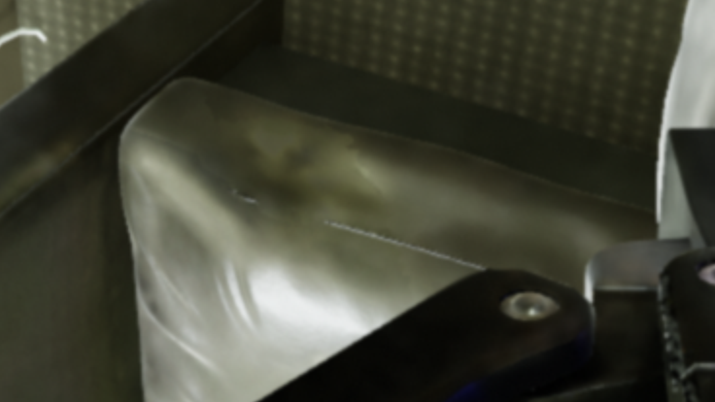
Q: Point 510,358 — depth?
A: around 0.4 feet
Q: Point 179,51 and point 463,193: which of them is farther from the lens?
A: point 179,51
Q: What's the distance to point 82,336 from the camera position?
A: around 4.5 feet
